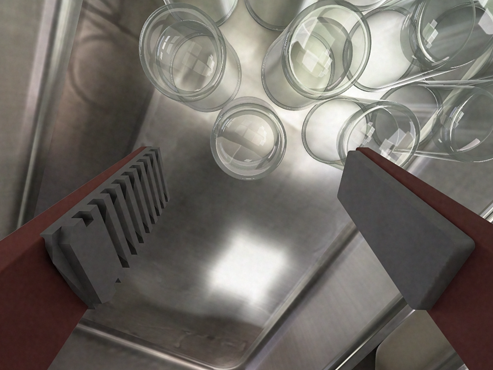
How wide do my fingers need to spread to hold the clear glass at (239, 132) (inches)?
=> 1.5 inches
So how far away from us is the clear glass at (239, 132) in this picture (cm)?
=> 10.9 centimetres
